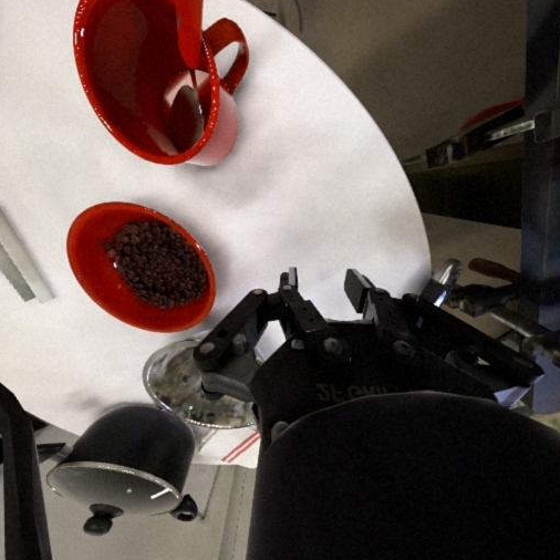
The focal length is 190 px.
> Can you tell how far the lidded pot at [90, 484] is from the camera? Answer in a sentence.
The estimated depth of the lidded pot at [90, 484] from the camera is 32.7 cm.
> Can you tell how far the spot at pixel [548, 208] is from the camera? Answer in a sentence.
The estimated depth of the spot at pixel [548, 208] from the camera is 15.3 cm.
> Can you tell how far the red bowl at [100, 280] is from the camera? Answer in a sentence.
The estimated depth of the red bowl at [100, 280] from the camera is 23.6 cm.
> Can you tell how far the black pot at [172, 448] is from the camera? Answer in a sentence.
The estimated depth of the black pot at [172, 448] from the camera is 38.6 cm.
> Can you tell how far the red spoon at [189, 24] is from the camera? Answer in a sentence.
The estimated depth of the red spoon at [189, 24] from the camera is 9.7 cm.
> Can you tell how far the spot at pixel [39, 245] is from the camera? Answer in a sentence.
The estimated depth of the spot at pixel [39, 245] from the camera is 26.1 cm.
